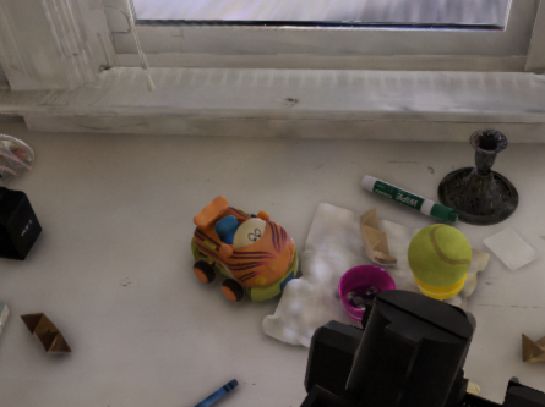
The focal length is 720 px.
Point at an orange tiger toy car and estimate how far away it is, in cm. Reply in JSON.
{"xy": [246, 262], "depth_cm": 74.3}
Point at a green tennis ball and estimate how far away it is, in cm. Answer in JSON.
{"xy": [436, 248], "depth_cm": 69.4}
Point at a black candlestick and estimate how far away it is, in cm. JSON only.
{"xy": [483, 175], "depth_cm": 82.2}
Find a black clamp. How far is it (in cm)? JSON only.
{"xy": [11, 242], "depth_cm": 84.7}
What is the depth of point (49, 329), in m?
0.739
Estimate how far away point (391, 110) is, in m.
0.865
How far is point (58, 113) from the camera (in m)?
0.919
